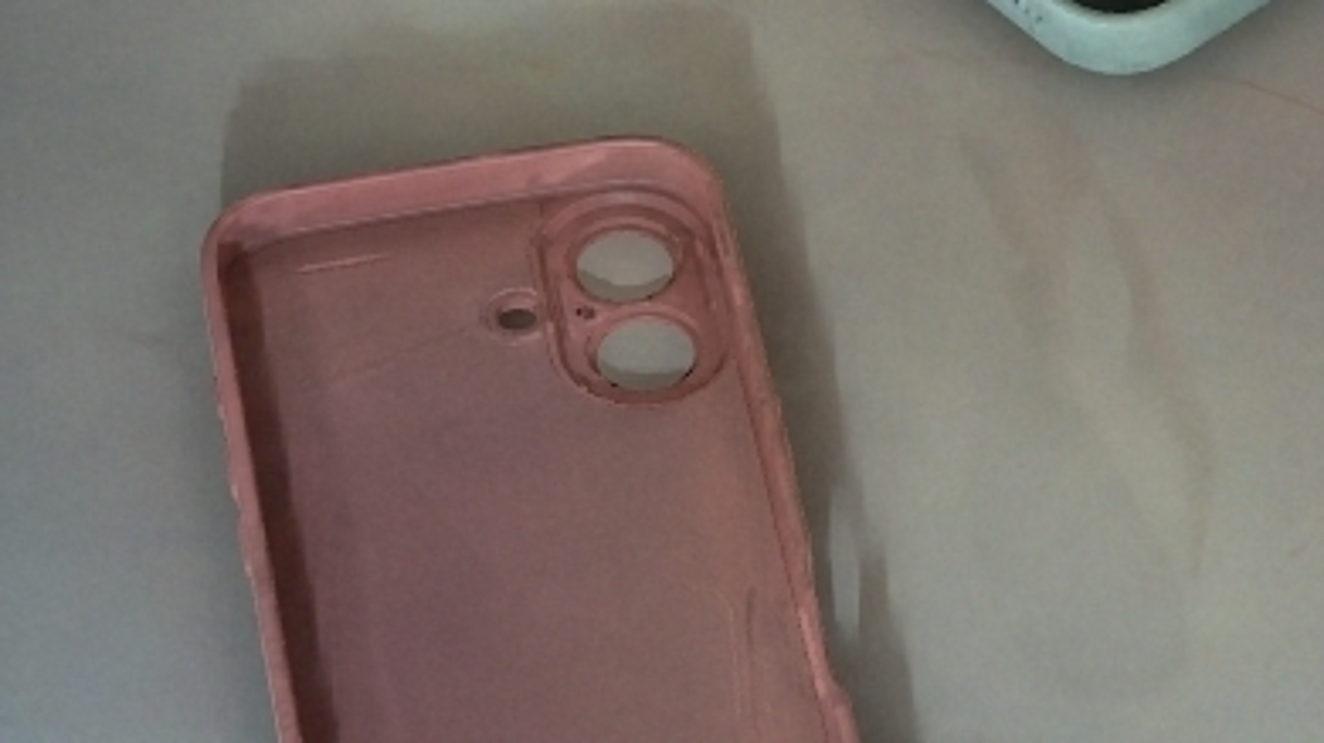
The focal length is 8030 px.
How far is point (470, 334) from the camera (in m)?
1.128
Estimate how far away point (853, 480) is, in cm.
111.3
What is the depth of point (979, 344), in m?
1.131
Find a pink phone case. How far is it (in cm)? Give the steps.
Pixel: (385, 490)
Endpoints: (237, 518), (785, 427)
Span in pixels = sqrt((785 - 237)^2 + (518 - 427)^2) = 556 px
True span ≈ 7.6 cm
Depth = focal length * true span / span in pixels = 8030 * 7.6 / 556 = 109.8 cm
